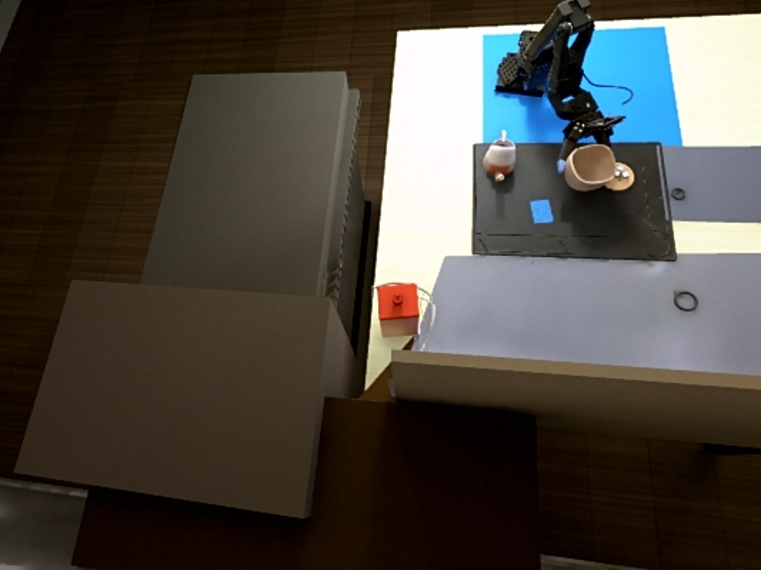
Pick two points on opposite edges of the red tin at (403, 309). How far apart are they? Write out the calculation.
Actual size: about 6.9 cm
Endpoints: (378, 312), (419, 308)
Apparent size = sqrt((419 - 378)^2 + (312 - 308)^2) = 41 px
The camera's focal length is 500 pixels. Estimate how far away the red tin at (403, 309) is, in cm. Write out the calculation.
Distance = focal length * actual size / apparent size = 500 * 6.9 / 41 = 84.1 cm
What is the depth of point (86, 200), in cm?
212.5
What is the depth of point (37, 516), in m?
1.150
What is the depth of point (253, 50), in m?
2.260
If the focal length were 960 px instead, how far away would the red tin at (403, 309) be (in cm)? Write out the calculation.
Distance = focal length * actual size / apparent size = 960 * 6.9 / 41 = 161.6 cm
